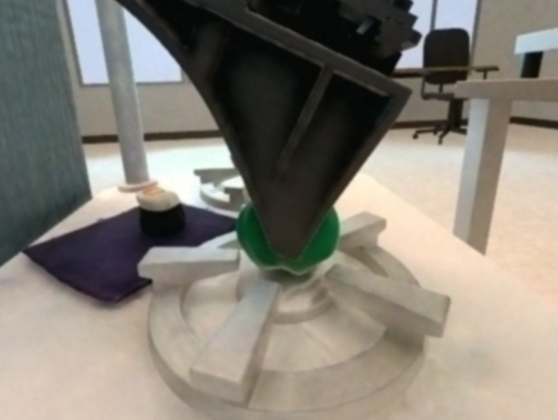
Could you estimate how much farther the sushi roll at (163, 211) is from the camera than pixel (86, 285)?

3.9 centimeters

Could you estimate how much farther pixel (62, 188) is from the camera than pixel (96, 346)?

12.6 centimeters

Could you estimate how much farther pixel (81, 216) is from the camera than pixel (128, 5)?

18.2 centimeters

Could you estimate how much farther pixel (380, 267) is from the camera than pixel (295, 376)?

5.9 centimeters

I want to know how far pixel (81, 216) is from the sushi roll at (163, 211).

11.0 centimeters

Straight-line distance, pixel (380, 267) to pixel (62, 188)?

26.5 centimeters

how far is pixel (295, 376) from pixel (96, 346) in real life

8.6 centimeters

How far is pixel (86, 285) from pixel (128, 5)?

14.0 centimeters

